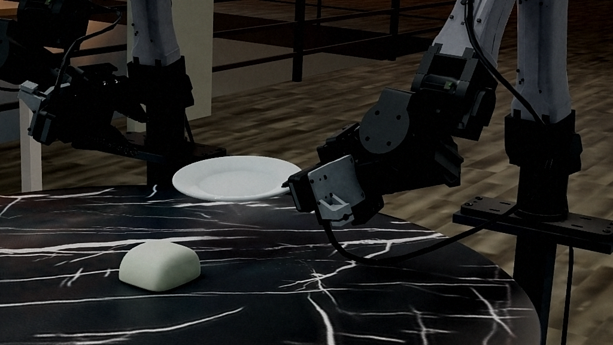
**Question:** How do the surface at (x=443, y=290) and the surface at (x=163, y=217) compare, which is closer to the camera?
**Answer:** the surface at (x=443, y=290)

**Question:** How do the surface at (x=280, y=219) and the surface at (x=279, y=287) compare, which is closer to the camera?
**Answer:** the surface at (x=279, y=287)

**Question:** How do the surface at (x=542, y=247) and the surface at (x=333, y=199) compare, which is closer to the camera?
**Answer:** the surface at (x=333, y=199)

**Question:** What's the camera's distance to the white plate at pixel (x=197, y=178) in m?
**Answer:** about 1.22m

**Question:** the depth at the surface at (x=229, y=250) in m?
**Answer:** about 1.21m

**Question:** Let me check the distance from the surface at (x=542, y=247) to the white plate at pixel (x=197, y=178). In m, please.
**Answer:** about 0.46m

